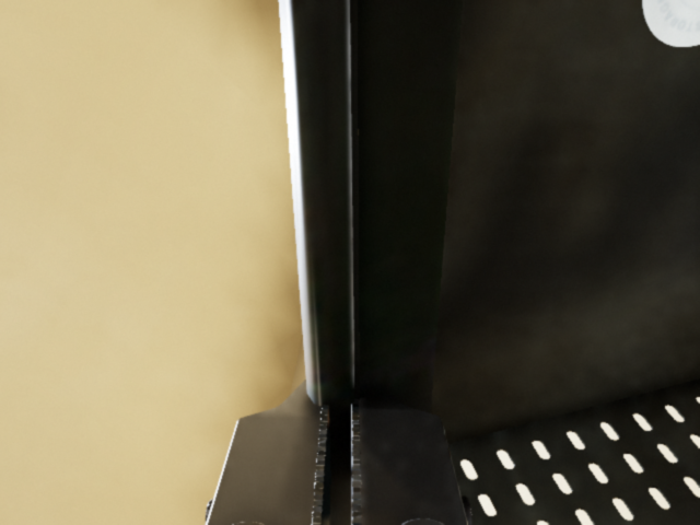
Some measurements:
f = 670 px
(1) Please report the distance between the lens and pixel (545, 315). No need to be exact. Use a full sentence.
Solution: From where the picture was taken, pixel (545, 315) is about 0.18 metres away.
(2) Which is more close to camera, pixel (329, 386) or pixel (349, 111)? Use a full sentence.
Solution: Of pixel (329, 386) and pixel (349, 111), the shallower in depth is pixel (349, 111).
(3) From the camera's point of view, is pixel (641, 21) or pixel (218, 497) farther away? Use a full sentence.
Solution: When pixel (218, 497) and pixel (641, 21) are compared by camera distance, the farther is pixel (641, 21).
